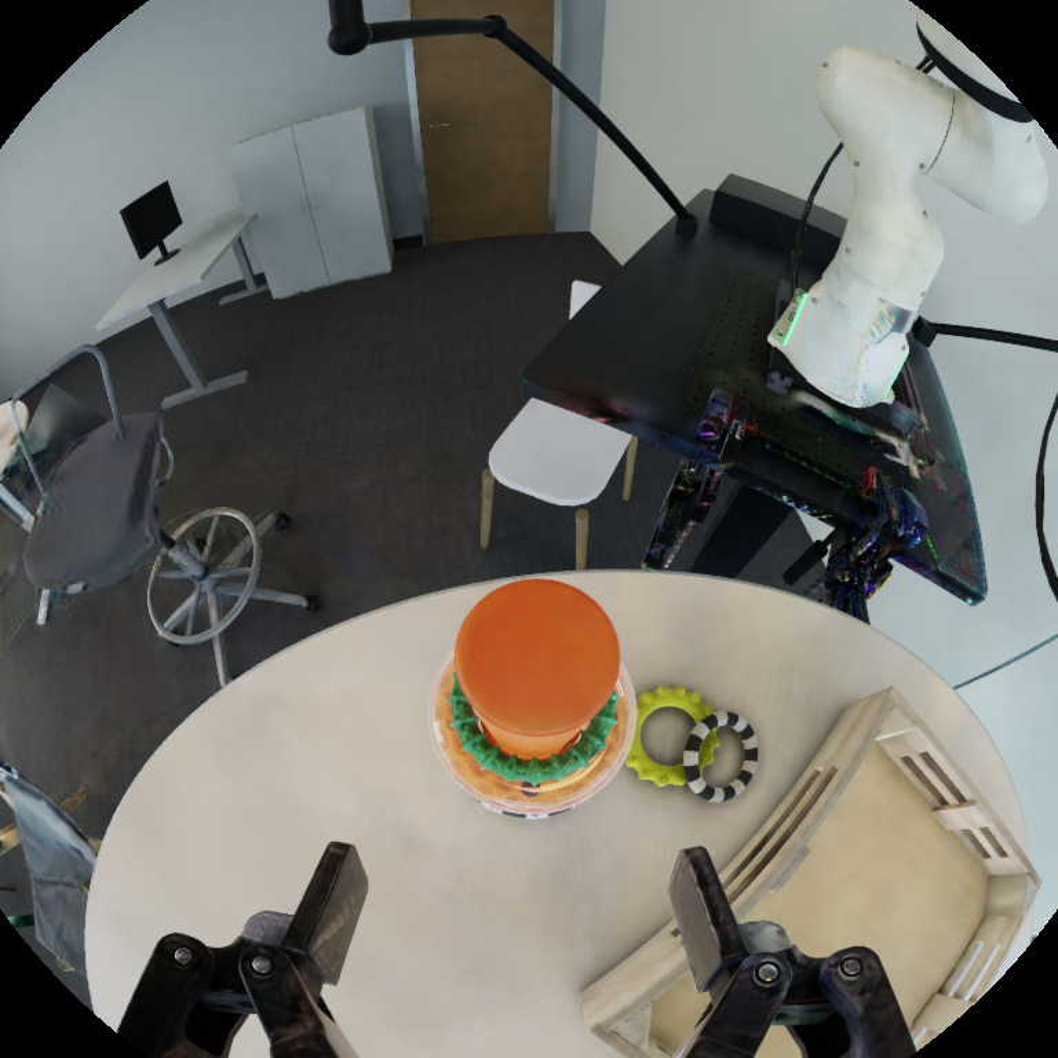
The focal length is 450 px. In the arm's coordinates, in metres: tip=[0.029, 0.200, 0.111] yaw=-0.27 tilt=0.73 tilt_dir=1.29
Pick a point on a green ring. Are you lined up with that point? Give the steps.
Green ring: at (532, 770)
Going straight down, the gripper lands at: (522, 812)
Gap right in the picture ≈ 0.004 m
Gap up in the picture ≈ 0.023 m
Picture right, in the arm's axes = (cos(yaw), sin(yaw)) = (cos(-0.27), sin(-0.27)) = (0.964, -0.267)
Picture up, in the arm's axes = (-sin(yaw), cos(yaw)) = (0.267, 0.964)
Move = gap right × picture right + gap up × picture up = 0.004 × (0.964, -0.267) + 0.023 × (0.267, 0.964) = (0.010, 0.021) m
Target = tip + move = (0.029, 0.200) + (0.010, 0.021) = (0.039, 0.221) m
Length of the move = √(0.010² + 0.021²) = 0.023 m
Lined up (within 0.02 m)? 0.023 ≥ 0.02, so no
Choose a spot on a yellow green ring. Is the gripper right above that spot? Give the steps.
Yellow green ring: at (663, 693)
Going straight down, the gripper lands at: (522, 812)
Gap right in the picture ≈ 0.090 m
Gap up in the picture ≈ 0.072 m
Picture right, in the arm's axes = (cos(yaw), sin(yaw)) = (cos(-0.27), sin(-0.27)) = (0.964, -0.267)
Picture up, in the arm's axes = (-sin(yaw), cos(yaw)) = (0.267, 0.964)
Move = gap right × picture right + gap up × picture up = 0.090 × (0.964, -0.267) + 0.072 × (0.267, 0.964) = (0.106, 0.045) m
Target = tip + move = (0.029, 0.200) + (0.106, 0.045) = (0.135, 0.245) m
Length of the move = √(0.106² + 0.045²) = 0.115 m
Lined up (within 0.02 m)? 0.115 ≥ 0.02, so no
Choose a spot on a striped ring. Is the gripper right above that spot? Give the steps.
Striped ring: at (751, 750)
Going straight down, the gripper lands at: (522, 812)
Gap right in the picture ≈ 0.150 m
Gap up in the picture ≈ 0.027 m
Picture right, in the arm's axes = (cos(yaw), sin(yaw)) = (cos(-0.27), sin(-0.27)) = (0.964, -0.267)
Picture up, in the arm's axes = (-sin(yaw), cos(yaw)) = (0.267, 0.964)
Move = gap right × picture right + gap up × picture up = 0.150 × (0.964, -0.267) + 0.027 × (0.267, 0.964) = (0.152, -0.014) m
Target = tip + move = (0.029, 0.200) + (0.152, -0.014) = (0.181, 0.186) m
Length of the move = √(0.152² + (-0.014)²) = 0.153 m
Lined up (within 0.02 m)? 0.153 ≥ 0.02, so no
